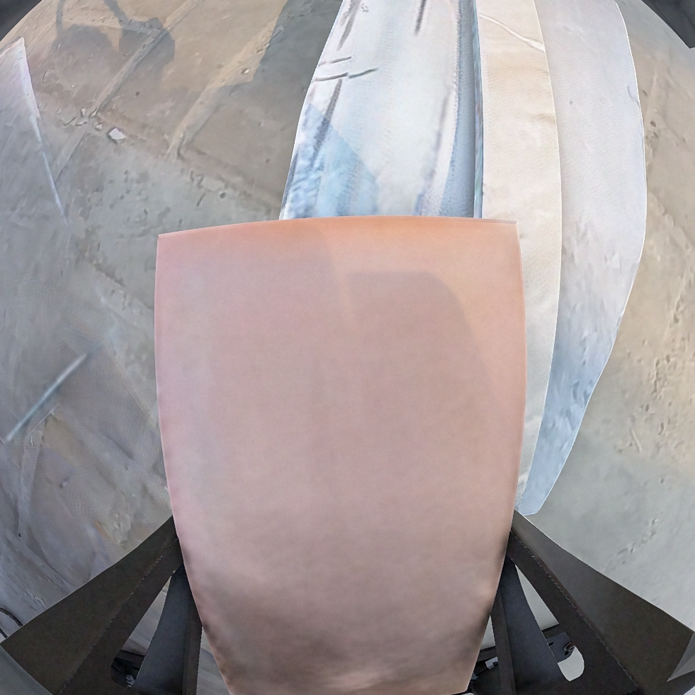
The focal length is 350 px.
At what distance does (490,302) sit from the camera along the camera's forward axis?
0.070m

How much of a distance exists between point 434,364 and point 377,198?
9.9cm

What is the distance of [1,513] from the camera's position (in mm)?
224

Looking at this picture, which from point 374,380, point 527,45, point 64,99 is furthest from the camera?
point 64,99

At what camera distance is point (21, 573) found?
229 millimetres

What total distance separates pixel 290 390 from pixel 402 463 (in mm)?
27

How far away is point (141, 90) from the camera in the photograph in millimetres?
202

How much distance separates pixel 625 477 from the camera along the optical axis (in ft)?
0.768

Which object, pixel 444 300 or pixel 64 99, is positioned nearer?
pixel 444 300

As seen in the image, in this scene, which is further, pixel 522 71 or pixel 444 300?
pixel 522 71

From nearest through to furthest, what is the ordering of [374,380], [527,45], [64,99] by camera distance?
1. [374,380]
2. [527,45]
3. [64,99]

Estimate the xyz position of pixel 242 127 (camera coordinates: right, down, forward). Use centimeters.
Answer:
(-7.4, -15.4, 20.8)

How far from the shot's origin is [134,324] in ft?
0.715

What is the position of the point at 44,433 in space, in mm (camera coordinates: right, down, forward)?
(-260, 74, 219)

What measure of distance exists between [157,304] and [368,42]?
0.564 feet

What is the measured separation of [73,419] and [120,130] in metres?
0.234

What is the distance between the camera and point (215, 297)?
6.9 cm

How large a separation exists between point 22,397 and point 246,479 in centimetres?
30.2

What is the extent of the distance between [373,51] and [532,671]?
25.2 centimetres

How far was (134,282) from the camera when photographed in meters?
0.216

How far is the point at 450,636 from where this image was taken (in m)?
0.072

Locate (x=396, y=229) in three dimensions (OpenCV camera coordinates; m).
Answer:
(0.010, -0.024, 0.069)

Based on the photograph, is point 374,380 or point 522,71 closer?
point 374,380
